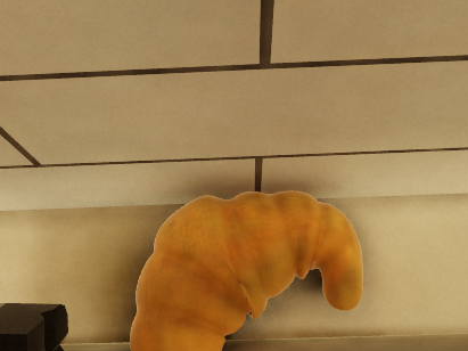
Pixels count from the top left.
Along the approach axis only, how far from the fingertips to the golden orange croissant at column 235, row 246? 2.5cm
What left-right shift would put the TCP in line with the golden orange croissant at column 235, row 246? left by 0.8cm
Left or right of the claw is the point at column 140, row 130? left
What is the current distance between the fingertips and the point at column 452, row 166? 6.2cm
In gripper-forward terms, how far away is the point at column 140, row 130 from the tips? 0.6cm
